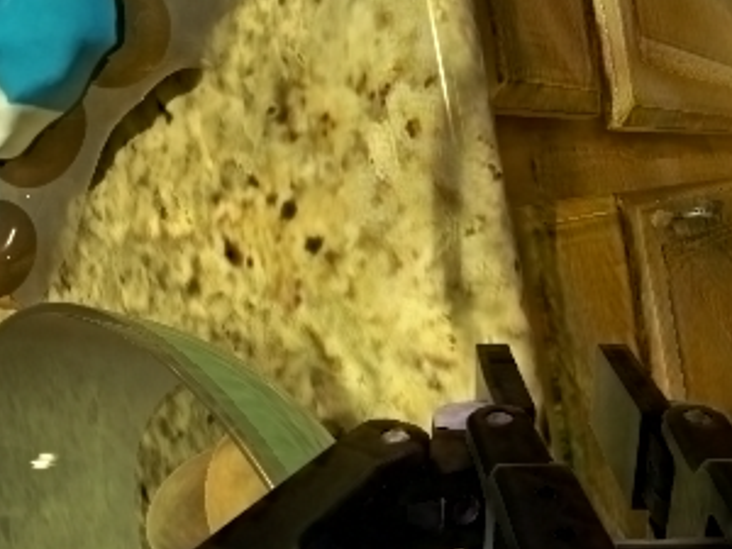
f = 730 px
Prompt: From where the camera stands, is the surface at [547, 191] or the surface at [379, 128] closer?
Response: the surface at [379, 128]

Prompt: Is it the case that the surface at [686, 494] lies farther from the camera than the surface at [513, 40]? Reply YES or NO.
Response: NO

Prompt: Is the surface at [577, 162] nearer to the point the photo was taken from than the surface at [452, 506]? Reply YES or NO.
Response: NO

Prompt: distance camera the surface at [667, 386]
[centimeters]
Response: 47.6 cm

